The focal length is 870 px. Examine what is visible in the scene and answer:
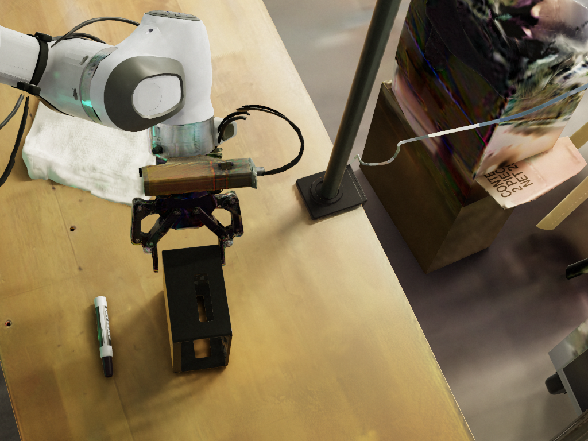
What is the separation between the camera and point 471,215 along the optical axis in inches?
80.72

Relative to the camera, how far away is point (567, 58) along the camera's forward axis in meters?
1.63

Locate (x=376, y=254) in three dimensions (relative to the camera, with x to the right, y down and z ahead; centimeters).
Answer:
(13.1, 5.3, 137.1)

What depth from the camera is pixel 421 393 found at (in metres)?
1.27

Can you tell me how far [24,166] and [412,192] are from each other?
1.09m

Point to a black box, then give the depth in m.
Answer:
(192, 263), 1.180 m

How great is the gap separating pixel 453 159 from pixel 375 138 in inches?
15.34

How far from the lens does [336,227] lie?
138.4cm

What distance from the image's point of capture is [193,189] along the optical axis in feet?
3.46

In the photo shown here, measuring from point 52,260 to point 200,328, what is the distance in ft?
0.99

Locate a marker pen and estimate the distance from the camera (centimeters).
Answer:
(102, 321), 125.0 centimeters

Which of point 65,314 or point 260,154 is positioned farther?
point 260,154

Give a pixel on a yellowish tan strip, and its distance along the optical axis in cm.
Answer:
(581,195), 220.7 cm

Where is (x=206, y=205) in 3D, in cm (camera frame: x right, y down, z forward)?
(-11.7, -2.0, 116.0)

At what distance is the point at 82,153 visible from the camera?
1.38 m

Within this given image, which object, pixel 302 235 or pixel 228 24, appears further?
pixel 228 24

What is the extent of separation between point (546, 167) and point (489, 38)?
40.3 centimetres

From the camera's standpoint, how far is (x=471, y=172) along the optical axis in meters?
1.86

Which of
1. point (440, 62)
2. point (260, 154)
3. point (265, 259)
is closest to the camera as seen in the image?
point (265, 259)

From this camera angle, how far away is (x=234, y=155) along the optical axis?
142.5cm
